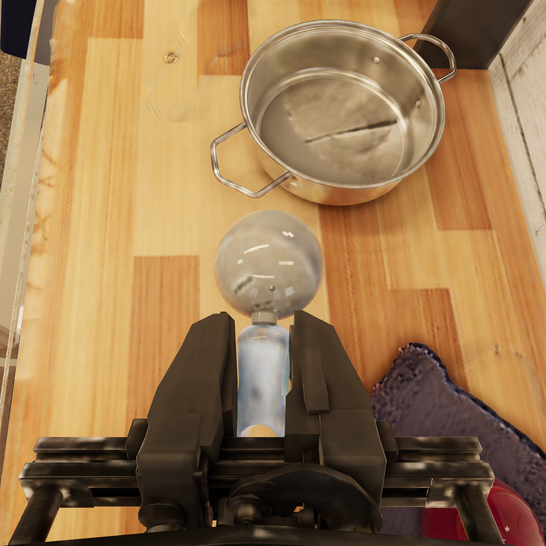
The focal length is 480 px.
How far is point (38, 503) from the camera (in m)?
0.096
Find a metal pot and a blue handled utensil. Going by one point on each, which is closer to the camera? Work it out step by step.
Metal pot: pixel (299, 84), depth ≈ 26.5 cm
Blue handled utensil: pixel (280, 255), depth ≈ 13.9 cm
Comparison: 13.9 < 26.5
Answer: blue handled utensil
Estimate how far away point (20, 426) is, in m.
0.193
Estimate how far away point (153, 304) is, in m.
0.215
